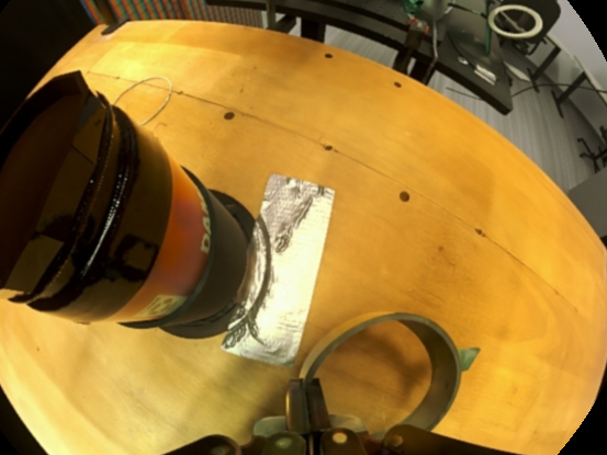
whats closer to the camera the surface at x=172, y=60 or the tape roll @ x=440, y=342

The tape roll @ x=440, y=342 is nearer the lens.

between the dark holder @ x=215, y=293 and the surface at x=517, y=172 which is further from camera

The surface at x=517, y=172.

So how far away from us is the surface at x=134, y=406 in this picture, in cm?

That's 12 centimetres.

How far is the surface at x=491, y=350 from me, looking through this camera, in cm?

I'd say 14 centimetres.

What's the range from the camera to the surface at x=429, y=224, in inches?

About 7 inches.

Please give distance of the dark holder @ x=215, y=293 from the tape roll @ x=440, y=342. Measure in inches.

Straight line: 4 inches.

